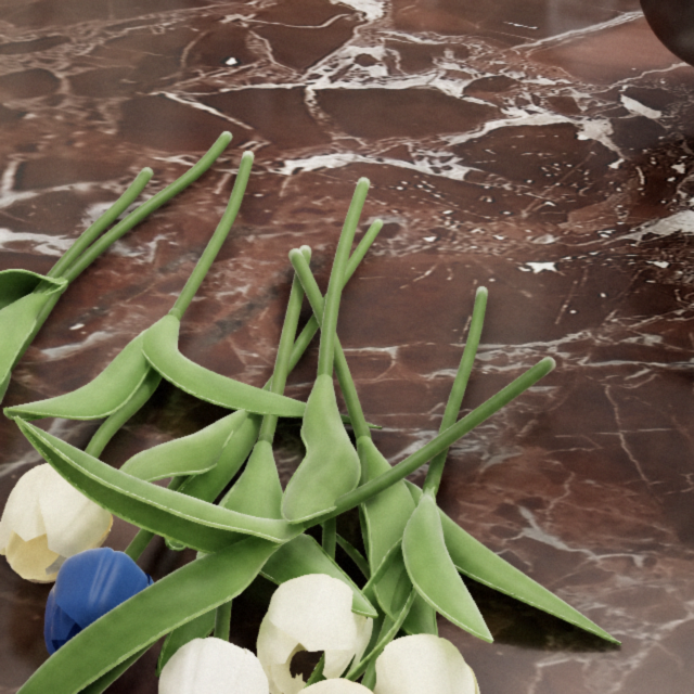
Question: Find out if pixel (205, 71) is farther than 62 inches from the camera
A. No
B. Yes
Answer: A

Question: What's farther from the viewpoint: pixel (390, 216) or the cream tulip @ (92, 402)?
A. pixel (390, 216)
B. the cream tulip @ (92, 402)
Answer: A

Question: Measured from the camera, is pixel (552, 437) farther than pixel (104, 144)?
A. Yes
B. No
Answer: B

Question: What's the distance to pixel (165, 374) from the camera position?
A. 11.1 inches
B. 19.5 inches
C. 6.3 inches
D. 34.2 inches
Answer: D

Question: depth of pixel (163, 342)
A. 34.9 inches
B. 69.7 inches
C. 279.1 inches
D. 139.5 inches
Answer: A

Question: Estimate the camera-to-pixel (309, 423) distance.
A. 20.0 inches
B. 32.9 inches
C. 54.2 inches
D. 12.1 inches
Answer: B

